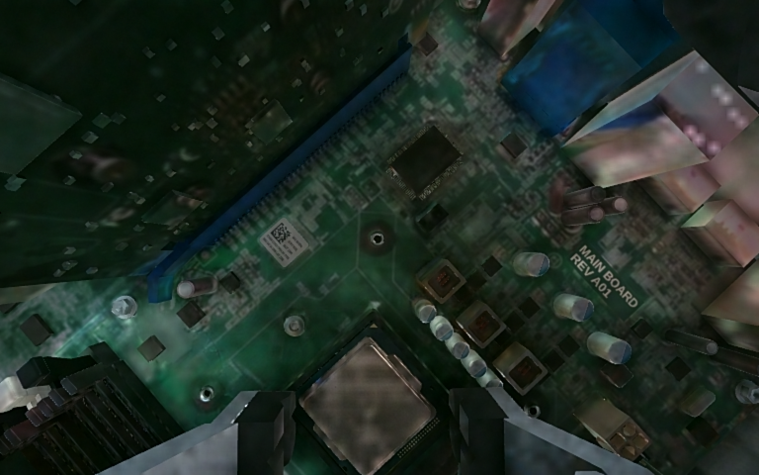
<question>In the wrist cam view, is point x=455, y=180 up or down from where the gripper points, and by how much? Round it. Write numbers in words.</question>
<answer>Up seven centimetres</answer>
<question>How far does the hand need to go straight ahead to be even with point x=174, y=370? Round it. Write numbers in words.</question>
<answer>One centimetre</answer>
<question>the depth at point x=720, y=436? Round it. Write numbers in words.</question>
<answer>Nine centimetres</answer>
<question>Are you pointing at point x=174, y=370 closely enough that the miss is under 3 centimetres? Yes or no?</question>
<answer>No</answer>
<question>Looking down from my wrist, is point x=455, y=180 off to my left? Yes or no?</question>
<answer>No</answer>
<question>Is point x=720, y=436 on the gripper's right or left side?</question>
<answer>Right</answer>
